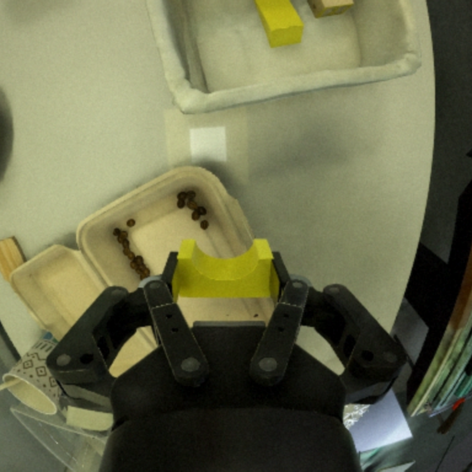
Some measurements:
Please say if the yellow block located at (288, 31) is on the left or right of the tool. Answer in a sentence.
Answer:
In the photo, the yellow block located at (288, 31) is found to the right of the gripper.
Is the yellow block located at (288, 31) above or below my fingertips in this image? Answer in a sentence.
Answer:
In the image, the yellow block located at (288, 31) is above the fingertips.
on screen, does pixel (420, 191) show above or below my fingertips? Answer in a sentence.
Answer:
In the camera image, pixel (420, 191) is above the fingertips.
